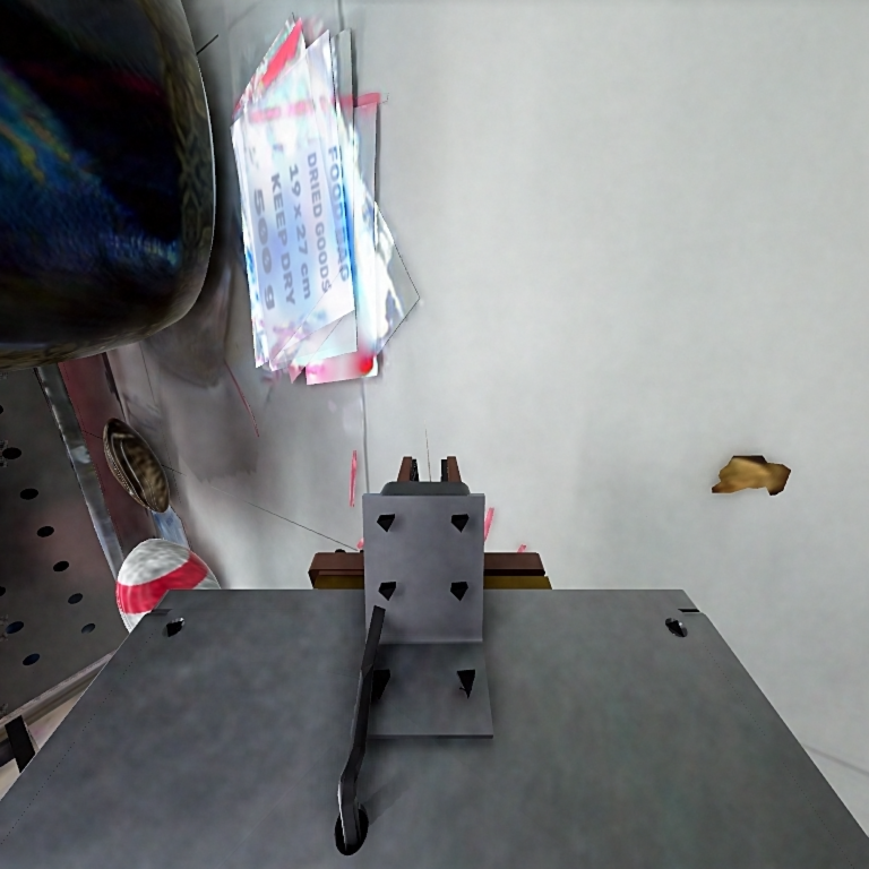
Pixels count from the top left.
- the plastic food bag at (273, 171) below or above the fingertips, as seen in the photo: above
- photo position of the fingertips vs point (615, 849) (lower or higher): higher
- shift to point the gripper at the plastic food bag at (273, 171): 6.6 in to the left, 6.6 in up
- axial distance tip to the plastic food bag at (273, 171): 11.9 in
